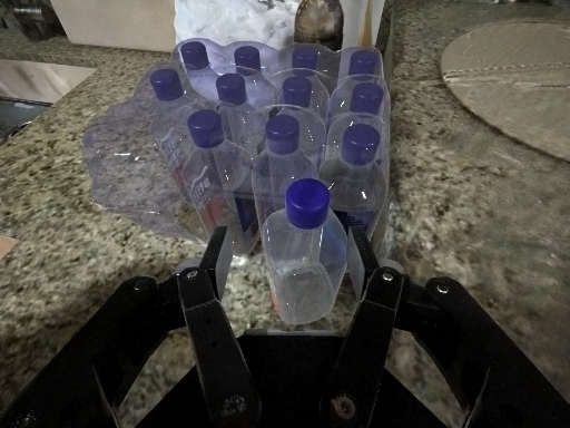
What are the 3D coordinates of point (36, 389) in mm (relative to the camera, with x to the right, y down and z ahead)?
(-65, 46, 73)

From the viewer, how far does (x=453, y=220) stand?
0.24 m

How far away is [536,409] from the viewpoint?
2.69 inches

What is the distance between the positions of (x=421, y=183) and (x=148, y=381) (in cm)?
32.6

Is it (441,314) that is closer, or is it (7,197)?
(441,314)

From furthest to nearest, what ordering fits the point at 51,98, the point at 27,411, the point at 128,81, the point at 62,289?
the point at 51,98, the point at 128,81, the point at 62,289, the point at 27,411

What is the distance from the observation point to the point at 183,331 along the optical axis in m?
0.30

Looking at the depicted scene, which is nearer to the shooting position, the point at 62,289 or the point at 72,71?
the point at 62,289

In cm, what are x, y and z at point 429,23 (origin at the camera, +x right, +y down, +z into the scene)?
(25.3, -33.3, 49.3)

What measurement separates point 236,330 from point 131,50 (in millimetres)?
770

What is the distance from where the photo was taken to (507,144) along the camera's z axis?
0.976 feet

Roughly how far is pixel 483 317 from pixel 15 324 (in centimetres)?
43.4

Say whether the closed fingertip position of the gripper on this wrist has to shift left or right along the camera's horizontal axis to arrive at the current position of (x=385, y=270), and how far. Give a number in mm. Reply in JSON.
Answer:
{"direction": "right", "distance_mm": 39}

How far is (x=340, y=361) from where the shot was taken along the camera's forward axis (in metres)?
0.07

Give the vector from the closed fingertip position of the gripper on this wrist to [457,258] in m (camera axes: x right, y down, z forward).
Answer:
(0.132, 0.022, 0.056)

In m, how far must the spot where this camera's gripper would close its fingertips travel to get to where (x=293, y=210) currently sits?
0.02

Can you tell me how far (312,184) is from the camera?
0.596 ft

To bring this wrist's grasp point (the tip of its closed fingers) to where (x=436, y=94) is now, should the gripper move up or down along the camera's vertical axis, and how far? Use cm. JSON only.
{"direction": "up", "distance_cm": 16.5}

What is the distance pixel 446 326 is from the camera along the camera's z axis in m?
0.11

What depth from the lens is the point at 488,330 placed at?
88 millimetres

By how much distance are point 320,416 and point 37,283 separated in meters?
0.41

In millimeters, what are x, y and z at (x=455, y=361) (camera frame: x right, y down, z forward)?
(58, 50, 95)

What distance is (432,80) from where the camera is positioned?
37.8 cm

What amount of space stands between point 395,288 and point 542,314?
0.17 m

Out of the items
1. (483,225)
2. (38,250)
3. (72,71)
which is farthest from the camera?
(72,71)

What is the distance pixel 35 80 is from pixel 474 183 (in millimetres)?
1082
